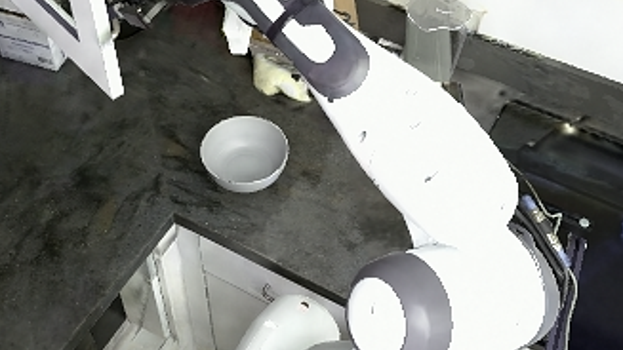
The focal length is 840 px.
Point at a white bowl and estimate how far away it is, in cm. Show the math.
Pixel: (241, 143)
Edge pixels: (200, 154), (287, 154)
Span in pixels = 287 - 200 = 87 px
Actual span: about 17.1 cm
Depth = focal length * actual span / span in pixels = 840 * 17.1 / 87 = 165.1 cm
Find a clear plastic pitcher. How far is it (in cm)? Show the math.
Pixel: (431, 0)
Edge pixels: (405, 10), (470, 10)
Span in pixels = 470 - 405 = 65 px
Actual span: about 13.1 cm
Depth = focal length * actual span / span in pixels = 840 * 13.1 / 65 = 169.3 cm
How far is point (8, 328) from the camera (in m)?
1.46
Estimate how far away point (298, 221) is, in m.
1.60
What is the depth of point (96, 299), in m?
1.49
